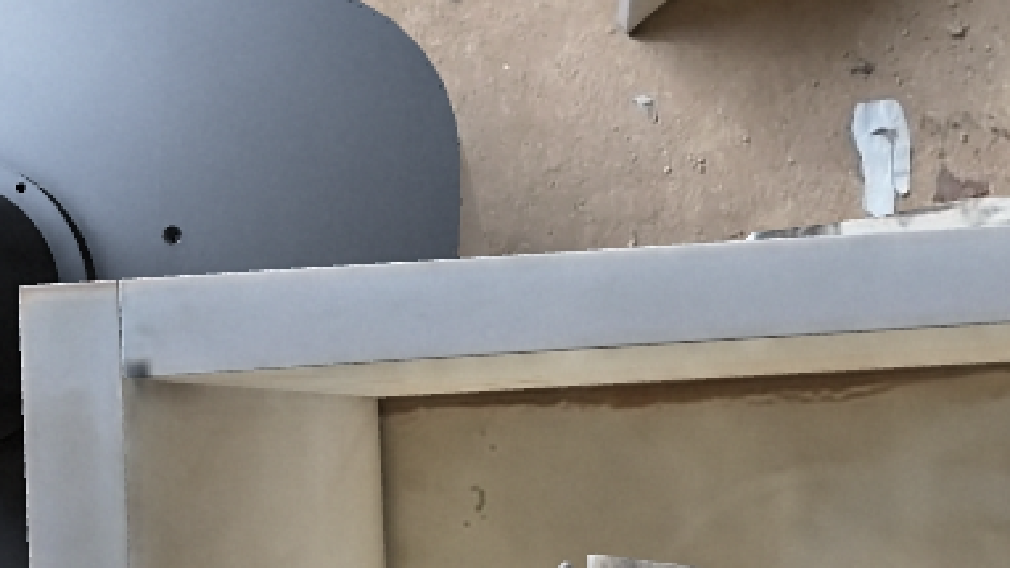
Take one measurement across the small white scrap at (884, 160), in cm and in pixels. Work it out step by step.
Real size ≈ 12.7 cm
Opposite edges: (874, 100), (893, 206)
Apparent size = √((893 − 874)² + (206 − 100)²) = 108 px
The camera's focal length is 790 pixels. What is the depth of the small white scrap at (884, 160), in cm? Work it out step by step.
Depth = focal length × real size ÷ apparent size = 790 × 12.7 ÷ 108 = 92.9 cm
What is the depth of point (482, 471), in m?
0.36
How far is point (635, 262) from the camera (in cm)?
14.3
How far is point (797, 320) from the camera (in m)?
0.14
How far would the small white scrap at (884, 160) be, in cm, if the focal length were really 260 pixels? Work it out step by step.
Depth = focal length × real size ÷ apparent size = 260 × 12.7 ÷ 108 = 30.6 cm
